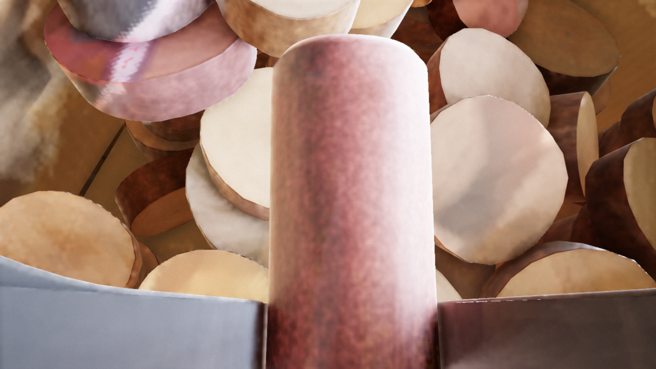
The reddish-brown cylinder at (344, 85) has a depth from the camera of 76 millimetres.
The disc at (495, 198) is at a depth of 162 millimetres.
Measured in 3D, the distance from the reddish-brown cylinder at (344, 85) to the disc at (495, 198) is 106 millimetres.
